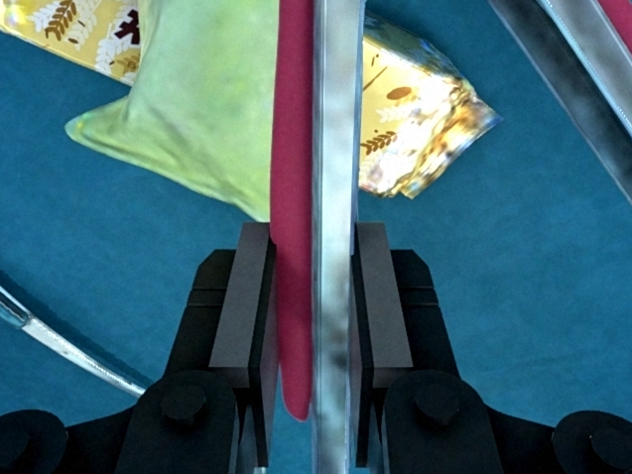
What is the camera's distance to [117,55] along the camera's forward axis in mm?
197

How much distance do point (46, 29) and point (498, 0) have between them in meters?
0.16

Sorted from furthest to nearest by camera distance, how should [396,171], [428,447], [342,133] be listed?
1. [396,171]
2. [342,133]
3. [428,447]

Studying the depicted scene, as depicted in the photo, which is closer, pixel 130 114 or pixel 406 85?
pixel 130 114

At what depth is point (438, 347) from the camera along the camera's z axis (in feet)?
0.26

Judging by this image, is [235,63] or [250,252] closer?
[250,252]

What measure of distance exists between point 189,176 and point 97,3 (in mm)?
65

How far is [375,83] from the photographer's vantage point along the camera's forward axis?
0.643ft

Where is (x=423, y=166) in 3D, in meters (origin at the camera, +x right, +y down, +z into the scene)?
(0.044, -0.029, 0.227)

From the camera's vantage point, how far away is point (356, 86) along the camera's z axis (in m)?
0.08

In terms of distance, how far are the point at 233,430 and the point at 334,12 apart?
0.06m

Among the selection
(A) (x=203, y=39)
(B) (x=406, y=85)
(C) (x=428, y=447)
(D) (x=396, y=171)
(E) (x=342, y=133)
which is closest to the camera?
(C) (x=428, y=447)

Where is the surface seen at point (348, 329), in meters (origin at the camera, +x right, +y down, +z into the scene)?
(0.006, 0.016, 0.096)

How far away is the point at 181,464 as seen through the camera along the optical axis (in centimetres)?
5.9

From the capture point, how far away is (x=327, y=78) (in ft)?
0.27

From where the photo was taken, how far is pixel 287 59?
85 millimetres

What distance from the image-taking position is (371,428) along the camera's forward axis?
2.97 inches

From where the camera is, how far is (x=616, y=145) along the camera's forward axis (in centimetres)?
10.4

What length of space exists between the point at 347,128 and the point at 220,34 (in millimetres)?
96

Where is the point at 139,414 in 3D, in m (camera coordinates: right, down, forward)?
(-0.020, 0.021, 0.065)

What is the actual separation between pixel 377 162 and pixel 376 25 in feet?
0.17

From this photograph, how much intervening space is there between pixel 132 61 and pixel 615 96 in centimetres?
16.5

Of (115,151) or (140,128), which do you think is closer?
(140,128)
